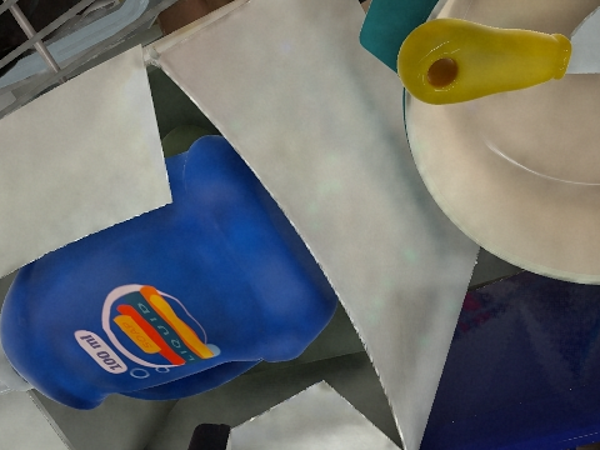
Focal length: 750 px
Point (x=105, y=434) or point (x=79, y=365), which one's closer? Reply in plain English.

Point (x=79, y=365), it seems.

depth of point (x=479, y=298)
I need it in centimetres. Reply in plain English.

Roughly 32.3 centimeters.

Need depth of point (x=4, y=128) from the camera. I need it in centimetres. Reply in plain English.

Depth: 21.0 centimeters.

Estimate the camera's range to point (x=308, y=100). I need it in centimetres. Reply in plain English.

Roughly 22.7 centimeters.

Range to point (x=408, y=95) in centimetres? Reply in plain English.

24.7 centimeters or so.

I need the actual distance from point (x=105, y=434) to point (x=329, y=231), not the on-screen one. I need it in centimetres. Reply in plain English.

About 14.2 centimeters.

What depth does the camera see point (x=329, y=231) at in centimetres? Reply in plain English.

The camera is 20.5 centimeters from point (x=329, y=231).

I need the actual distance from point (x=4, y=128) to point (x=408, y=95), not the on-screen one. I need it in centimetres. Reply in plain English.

They're about 12.6 centimeters apart.

